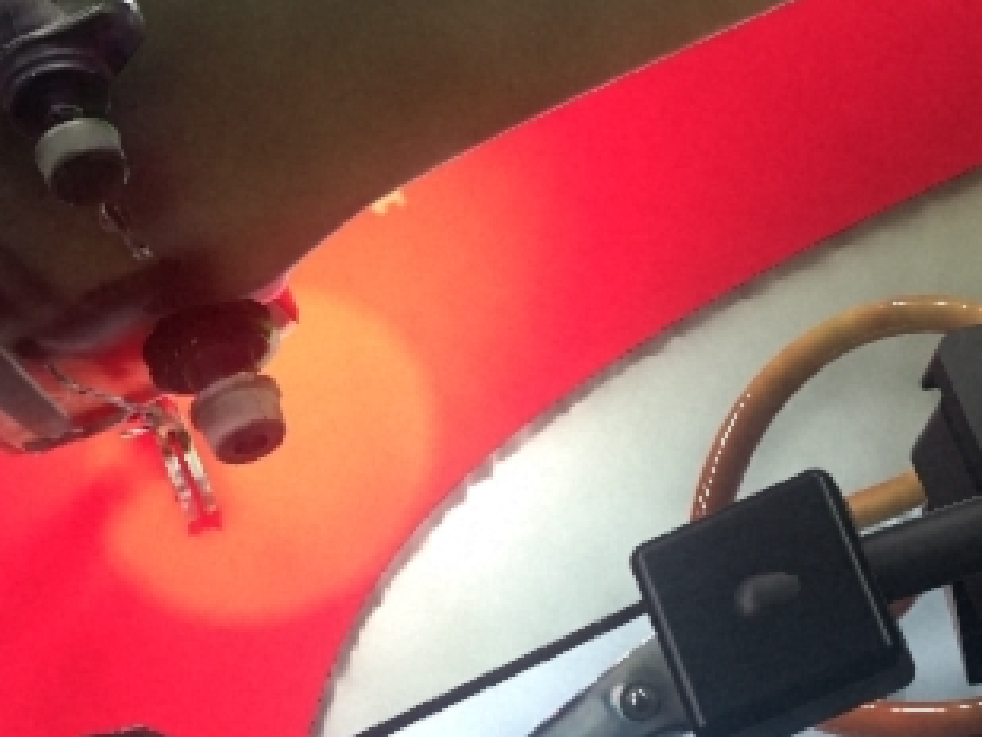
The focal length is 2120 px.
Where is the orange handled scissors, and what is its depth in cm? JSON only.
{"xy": [608, 719], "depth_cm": 52.9}
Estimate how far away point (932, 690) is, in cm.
55.4
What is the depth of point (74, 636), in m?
0.593
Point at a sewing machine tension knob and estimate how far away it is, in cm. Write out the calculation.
Position in the image: (243, 417)
Edges: (226, 378), (253, 460)
Apparent span = √((253 − 226)² + (460 − 378)²) = 86 px
Actual span ≈ 2.0 cm
Distance = focal length × actual span ÷ apparent span = 2120 × 2.0 ÷ 86 = 49.3 cm
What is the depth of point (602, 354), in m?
0.595
